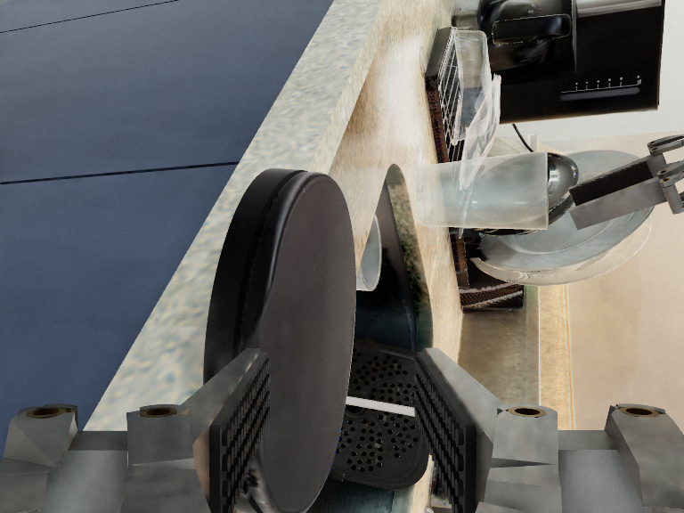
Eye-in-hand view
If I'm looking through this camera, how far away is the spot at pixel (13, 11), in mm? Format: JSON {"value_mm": 1043}
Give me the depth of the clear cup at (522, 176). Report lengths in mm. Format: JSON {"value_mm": 644}
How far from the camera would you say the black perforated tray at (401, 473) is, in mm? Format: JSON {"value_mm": 661}
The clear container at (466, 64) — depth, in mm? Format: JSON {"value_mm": 812}
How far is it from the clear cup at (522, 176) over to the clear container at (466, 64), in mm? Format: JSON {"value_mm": 237}
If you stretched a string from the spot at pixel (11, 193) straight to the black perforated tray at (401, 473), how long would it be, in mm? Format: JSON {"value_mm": 457}
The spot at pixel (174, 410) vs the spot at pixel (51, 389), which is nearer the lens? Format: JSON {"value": "spot at pixel (174, 410)"}
